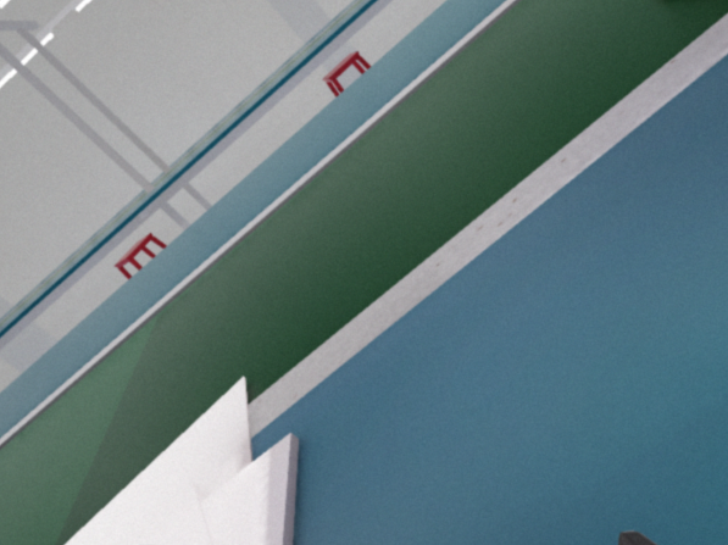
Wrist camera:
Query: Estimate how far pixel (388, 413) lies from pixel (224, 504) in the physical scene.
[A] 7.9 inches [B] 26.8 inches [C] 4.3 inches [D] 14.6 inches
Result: C
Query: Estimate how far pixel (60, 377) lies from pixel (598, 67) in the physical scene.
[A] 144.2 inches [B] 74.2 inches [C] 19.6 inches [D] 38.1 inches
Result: D
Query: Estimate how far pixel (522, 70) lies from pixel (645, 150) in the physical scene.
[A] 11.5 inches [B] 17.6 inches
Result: A
